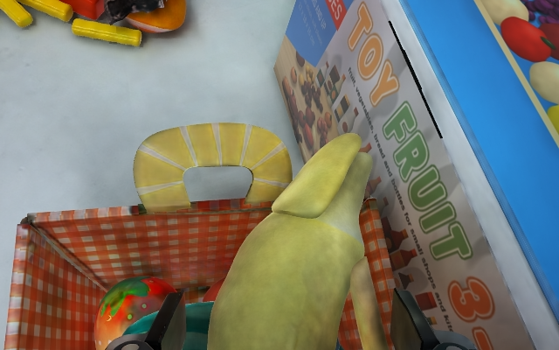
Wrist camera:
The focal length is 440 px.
(1) If the end effector wanted to touch the yellow fry seen at x=125, y=37, how should it shift along each of its own axes?
Solution: left 12.9 cm, up 12.8 cm, forward 19.4 cm
(2) left/right + up/down from the gripper's centerline to the toy fry seen at x=24, y=19
Solution: left 20.5 cm, up 14.0 cm
(3) From the gripper's perspective, how far above or below its aim is the spot at x=256, y=199?
Solution: up 3.3 cm
(4) How far do the arm's fingertips sit from the spot at x=356, y=115?
Solution: about 11.9 cm
(5) To aim the TCP right at the spot at x=164, y=164, is that up or down in the image?
Solution: up
(6) depth of the toy fry seen at x=24, y=19
Solution: about 34.5 cm
